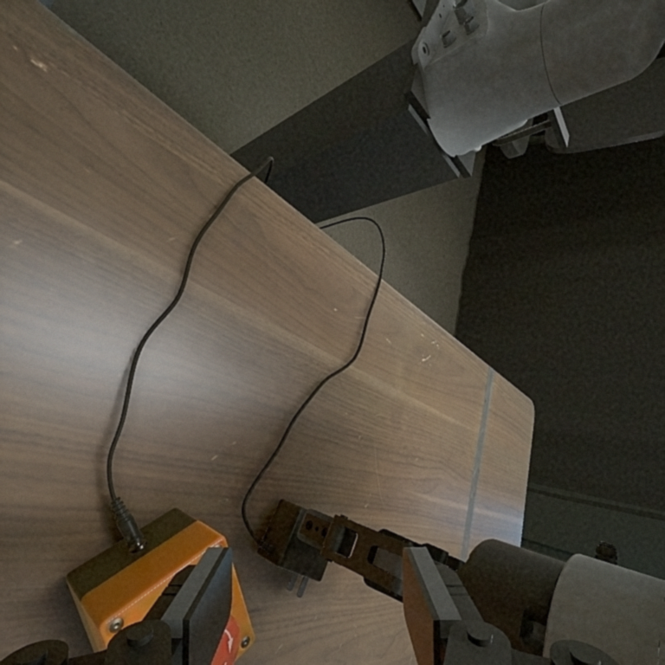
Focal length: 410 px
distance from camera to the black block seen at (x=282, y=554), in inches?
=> That's 12.4 inches.
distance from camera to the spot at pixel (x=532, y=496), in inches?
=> That's 69.0 inches.
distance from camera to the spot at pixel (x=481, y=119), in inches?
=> That's 20.2 inches.
